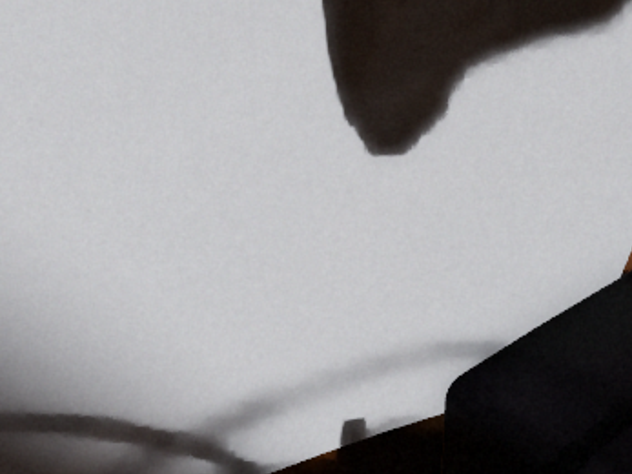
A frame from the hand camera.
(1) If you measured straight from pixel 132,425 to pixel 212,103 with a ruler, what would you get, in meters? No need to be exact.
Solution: 0.07 m
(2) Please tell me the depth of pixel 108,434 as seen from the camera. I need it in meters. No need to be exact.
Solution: 0.12 m
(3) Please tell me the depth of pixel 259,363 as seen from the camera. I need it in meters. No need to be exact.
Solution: 0.14 m
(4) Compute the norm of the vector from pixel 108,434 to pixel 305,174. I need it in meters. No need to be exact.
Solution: 0.07 m
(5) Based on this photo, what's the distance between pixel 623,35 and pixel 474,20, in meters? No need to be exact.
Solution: 0.06 m
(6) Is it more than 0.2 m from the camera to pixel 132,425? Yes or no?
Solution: no
